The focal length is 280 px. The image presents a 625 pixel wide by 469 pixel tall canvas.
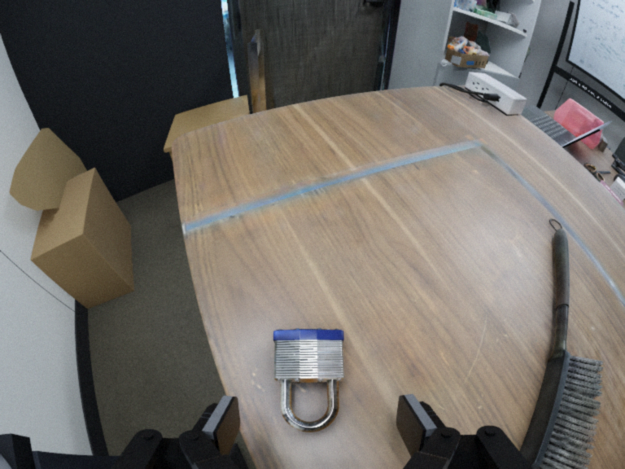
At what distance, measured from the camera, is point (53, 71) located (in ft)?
2.657

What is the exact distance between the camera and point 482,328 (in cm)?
21.8

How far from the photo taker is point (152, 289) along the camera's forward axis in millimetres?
1186

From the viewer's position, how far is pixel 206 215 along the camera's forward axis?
30.1cm

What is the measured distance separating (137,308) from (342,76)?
1806mm

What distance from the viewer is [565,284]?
21.6 cm

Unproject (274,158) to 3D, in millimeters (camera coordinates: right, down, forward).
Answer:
(-50, -100, 363)

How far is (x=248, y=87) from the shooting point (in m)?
1.476

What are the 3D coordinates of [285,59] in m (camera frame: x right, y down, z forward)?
(-0.159, -1.021, 1.433)

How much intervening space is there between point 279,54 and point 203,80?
17.85 inches

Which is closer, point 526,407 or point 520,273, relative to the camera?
point 526,407

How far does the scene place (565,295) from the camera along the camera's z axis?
20.8 centimetres

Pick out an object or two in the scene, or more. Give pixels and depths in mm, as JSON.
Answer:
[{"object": "metal padlock", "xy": [303, 346], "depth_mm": 190}, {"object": "grey hand brush", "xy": [570, 404], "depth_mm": 138}, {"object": "white box", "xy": [515, 100], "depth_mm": 460}]

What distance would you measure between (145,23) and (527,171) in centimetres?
156.6

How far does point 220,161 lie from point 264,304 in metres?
0.218

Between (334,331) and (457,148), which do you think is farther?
(457,148)

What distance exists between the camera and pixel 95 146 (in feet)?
4.045
